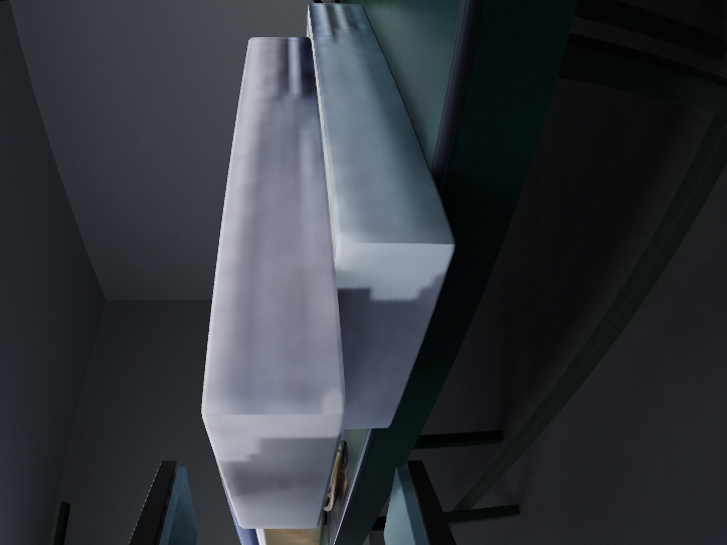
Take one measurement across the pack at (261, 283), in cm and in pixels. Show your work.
Actual span ≈ 3.0 cm
Endpoints: (214, 283), (336, 283)
Apparent span = 336 - 214 = 122 px
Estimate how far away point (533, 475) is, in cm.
141.3
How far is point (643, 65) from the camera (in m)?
0.371
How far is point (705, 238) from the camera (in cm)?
70.7
